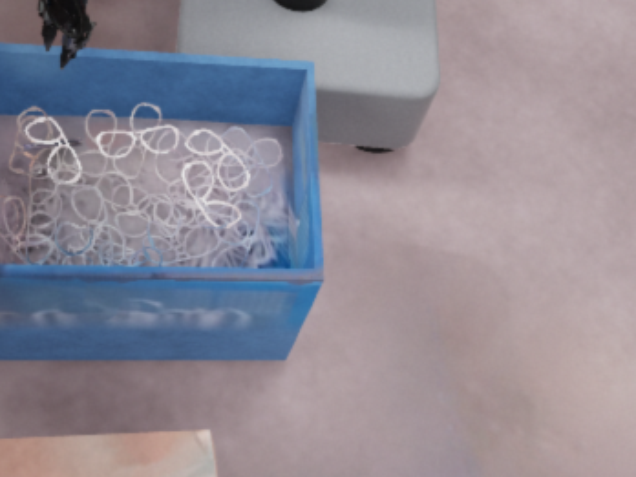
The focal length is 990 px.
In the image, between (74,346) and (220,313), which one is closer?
(220,313)

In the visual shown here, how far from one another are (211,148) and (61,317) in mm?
386

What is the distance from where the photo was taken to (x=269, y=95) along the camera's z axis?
1766 millimetres

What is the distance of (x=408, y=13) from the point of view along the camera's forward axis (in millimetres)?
1989

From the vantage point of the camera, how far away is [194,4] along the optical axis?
1917 mm

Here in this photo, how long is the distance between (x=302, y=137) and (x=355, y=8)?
1.295 feet

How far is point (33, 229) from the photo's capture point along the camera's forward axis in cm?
162.6

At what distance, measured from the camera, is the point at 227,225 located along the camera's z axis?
1630 millimetres

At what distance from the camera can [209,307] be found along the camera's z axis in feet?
5.311

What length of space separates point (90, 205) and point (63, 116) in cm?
21.1

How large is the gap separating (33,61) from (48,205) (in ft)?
0.797

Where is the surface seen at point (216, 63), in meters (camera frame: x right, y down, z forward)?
(-0.173, -0.299, 1.681)

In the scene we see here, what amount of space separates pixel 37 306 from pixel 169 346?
28.8 cm

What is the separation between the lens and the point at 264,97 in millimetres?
1770

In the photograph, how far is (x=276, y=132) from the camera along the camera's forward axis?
181.8 centimetres

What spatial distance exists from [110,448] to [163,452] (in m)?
0.065

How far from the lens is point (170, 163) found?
1.707m

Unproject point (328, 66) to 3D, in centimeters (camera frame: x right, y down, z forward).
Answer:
(1.9, -33.1, 189.9)

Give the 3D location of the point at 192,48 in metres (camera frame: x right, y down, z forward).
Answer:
(-0.237, -0.360, 1.870)
